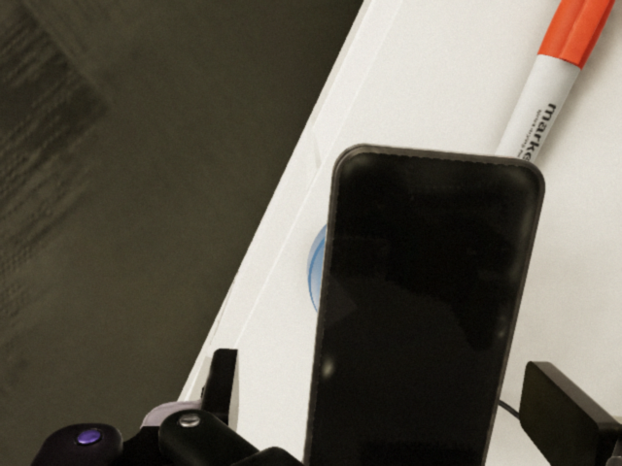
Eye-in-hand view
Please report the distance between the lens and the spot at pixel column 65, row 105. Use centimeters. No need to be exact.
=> Approximately 83 cm.
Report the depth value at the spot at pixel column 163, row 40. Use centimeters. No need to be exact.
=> Approximately 80 cm.
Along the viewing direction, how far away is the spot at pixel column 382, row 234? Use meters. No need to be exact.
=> Somewhere near 0.16 m.
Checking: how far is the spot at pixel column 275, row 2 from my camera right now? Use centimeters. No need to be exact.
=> Roughly 79 cm from the viewpoint.
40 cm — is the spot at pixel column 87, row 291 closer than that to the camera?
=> no
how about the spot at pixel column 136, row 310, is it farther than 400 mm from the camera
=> yes
